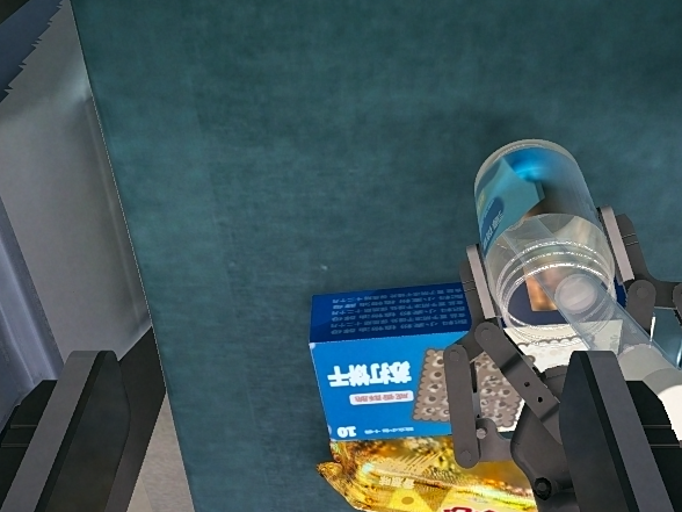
farther from viewpoint the clear jar at pixel column 530, row 217 vs the point at column 434, row 260: point at column 434, row 260
the point at column 225, row 211 z distance from camera (cm): 48.5
the point at column 633, row 164 range from camera (cm): 44.7
